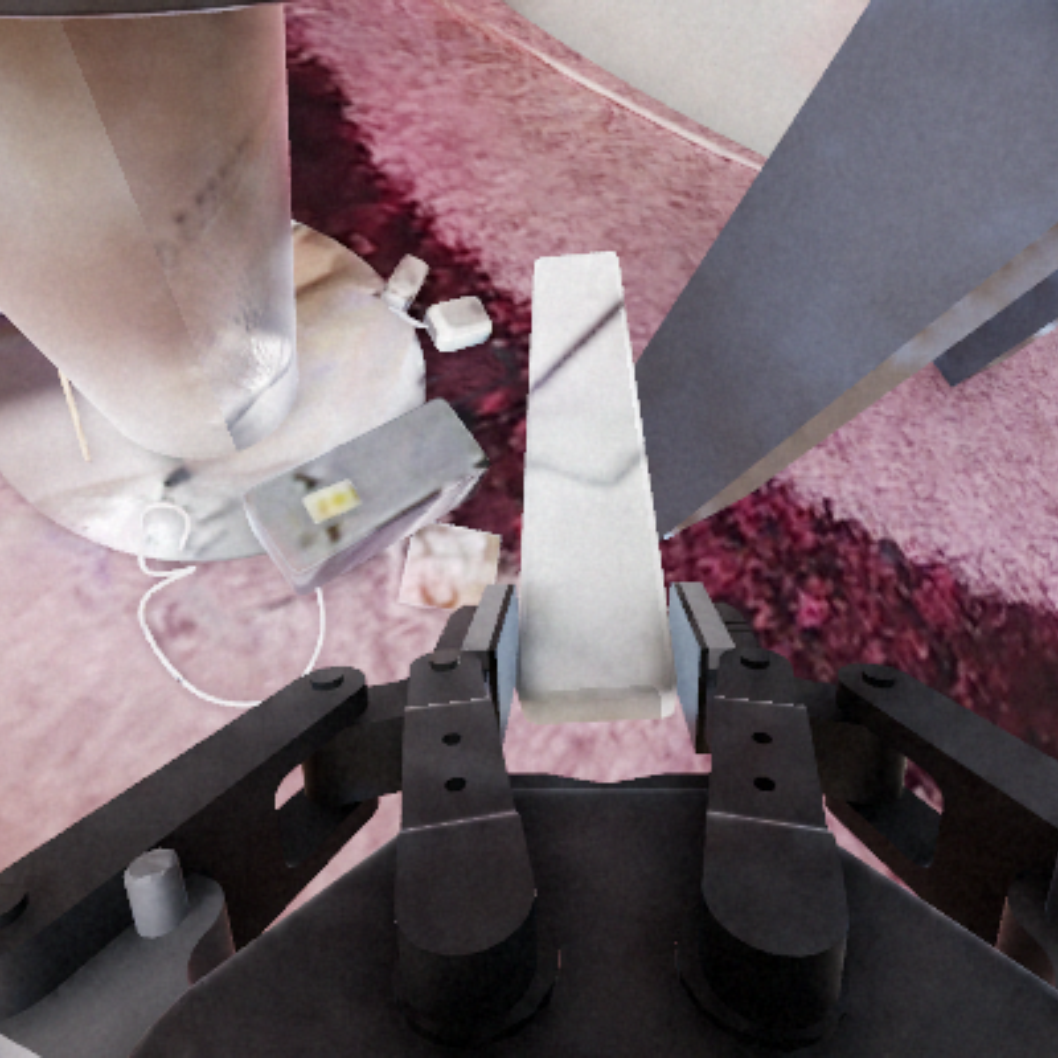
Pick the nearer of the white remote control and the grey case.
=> the white remote control
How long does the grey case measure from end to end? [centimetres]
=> 20.0 cm
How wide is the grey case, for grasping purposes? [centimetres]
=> 10.1 cm
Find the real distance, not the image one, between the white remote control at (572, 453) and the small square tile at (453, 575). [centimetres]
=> 44.6 cm
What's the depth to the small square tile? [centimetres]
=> 62.5 cm
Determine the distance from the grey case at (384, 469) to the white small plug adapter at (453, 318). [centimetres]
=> 22.3 cm
